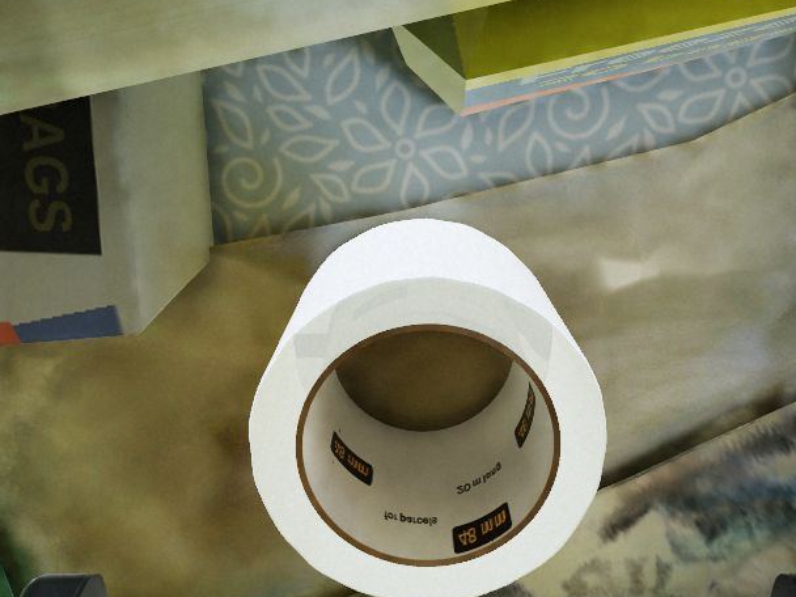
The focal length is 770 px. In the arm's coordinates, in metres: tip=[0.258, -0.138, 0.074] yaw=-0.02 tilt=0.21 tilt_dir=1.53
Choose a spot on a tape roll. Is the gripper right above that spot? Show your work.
Tape roll: at (325, 487)
Spot straight below the gripper: (428, 338)
Gap right in the image ≈ -0.018 m
Gap up in the image ≈ -0.011 m
Image right, in the arm's axes = (cos(yaw), sin(yaw)) = (cos(-0.02), sin(-0.02)) = (1.000, -0.020)
Image up, in the arm's axes = (-sin(yaw), cos(yaw)) = (0.020, 1.000)
Move = gap right · image right + gap up · image up = -0.018 · (1.000, -0.020) + (-0.011) · (0.020, 1.000) = (-0.018, -0.011) m
Target = tip + move = (0.258, -0.138) + (-0.018, -0.011) = (0.240, -0.149) m
Distance to move = √((-0.018)² + (-0.011)²) = 0.021 m
Lined up (within 0.02 m)? 0.021 ≥ 0.02, so no
